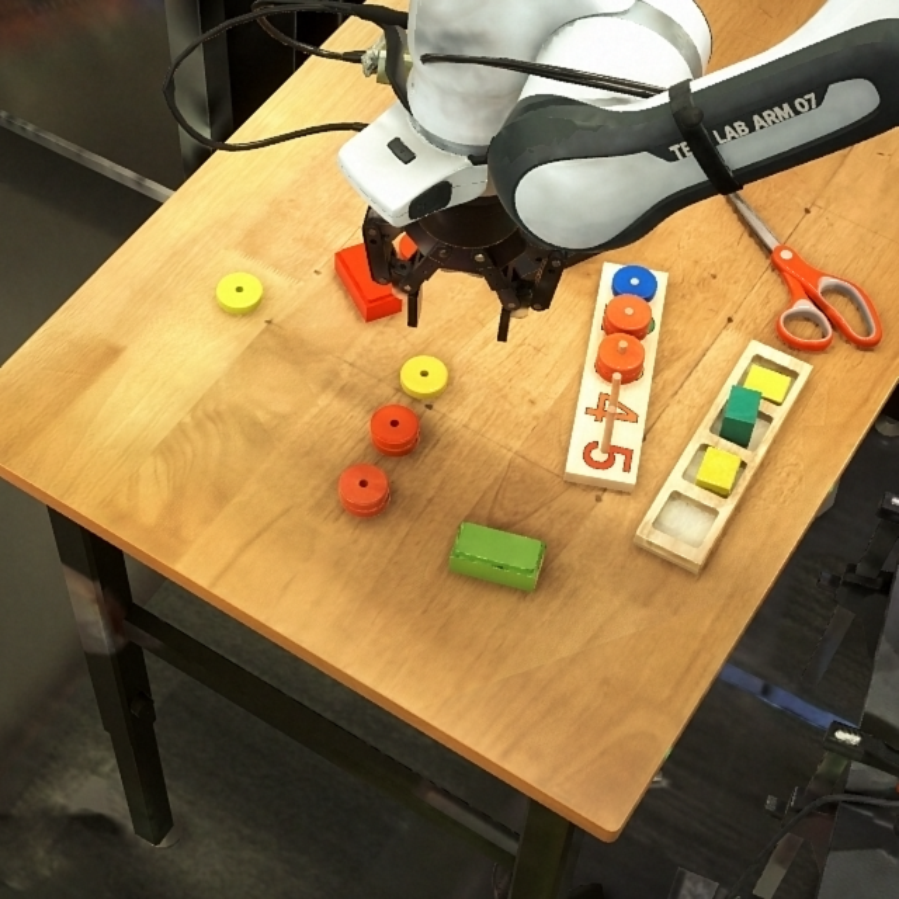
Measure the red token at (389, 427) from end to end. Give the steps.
True size ≈ 3.6 cm
Edge pixels: (369, 427), (418, 427)
Apparent size = 418 - 369 = 49 px
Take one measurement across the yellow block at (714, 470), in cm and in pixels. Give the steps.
True size ≈ 2.6 cm
Edge pixels: (701, 466), (734, 478)
Apparent size = sqrt((734 - 701)^2 + (478 - 466)^2) = 35 px
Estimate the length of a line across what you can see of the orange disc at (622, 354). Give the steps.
True size ≈ 3.7 cm
Edge pixels: (597, 354), (644, 354)
Apparent size = 644 - 597 = 47 px
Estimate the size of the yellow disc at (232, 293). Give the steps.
True size ≈ 3.7 cm
Edge pixels: (216, 293), (262, 293)
Apparent size = 262 - 216 = 46 px
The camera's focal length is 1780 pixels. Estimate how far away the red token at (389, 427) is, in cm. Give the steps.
Depth = focal length * true size / apparent size = 1780 * 3.6 / 49 = 130.8 cm
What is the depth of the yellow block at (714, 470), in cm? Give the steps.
Depth = focal length * true size / apparent size = 1780 * 2.6 / 35 = 132.2 cm
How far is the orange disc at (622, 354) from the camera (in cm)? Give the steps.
Depth = focal length * true size / apparent size = 1780 * 3.7 / 47 = 140.1 cm
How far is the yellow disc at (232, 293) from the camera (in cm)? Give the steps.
Depth = focal length * true size / apparent size = 1780 * 3.7 / 46 = 143.2 cm
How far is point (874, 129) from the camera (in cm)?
90.5
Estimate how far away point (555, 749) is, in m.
1.213
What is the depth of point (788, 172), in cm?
154.1
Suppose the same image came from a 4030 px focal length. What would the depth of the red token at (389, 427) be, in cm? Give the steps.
Depth = focal length * true size / apparent size = 4030 * 3.6 / 49 = 296.1 cm
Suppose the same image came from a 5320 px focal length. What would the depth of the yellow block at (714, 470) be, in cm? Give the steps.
Depth = focal length * true size / apparent size = 5320 * 2.6 / 35 = 395.2 cm
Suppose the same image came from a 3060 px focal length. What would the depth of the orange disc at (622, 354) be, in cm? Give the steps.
Depth = focal length * true size / apparent size = 3060 * 3.7 / 47 = 240.9 cm
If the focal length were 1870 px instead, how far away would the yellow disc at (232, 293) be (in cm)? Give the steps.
Depth = focal length * true size / apparent size = 1870 * 3.7 / 46 = 150.4 cm
